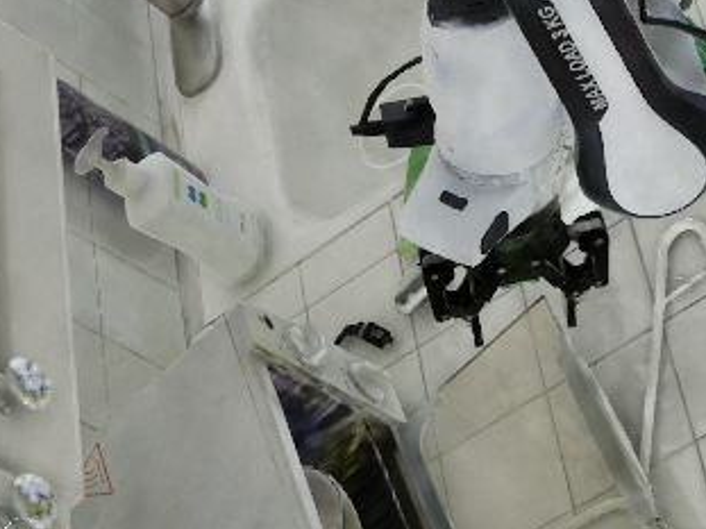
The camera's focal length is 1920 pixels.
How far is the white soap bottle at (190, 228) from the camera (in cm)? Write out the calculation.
Actual size ~ 6.5 cm
Edge pixels: (178, 249), (214, 190)
Size in the image = sqrt((214 - 178)**2 + (249 - 190)**2) = 69 px
Depth = focal length * actual size / size in the image = 1920 * 6.5 / 69 = 180.9 cm
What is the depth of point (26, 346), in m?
1.084
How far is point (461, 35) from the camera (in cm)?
120.6
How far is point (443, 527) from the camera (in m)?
1.496
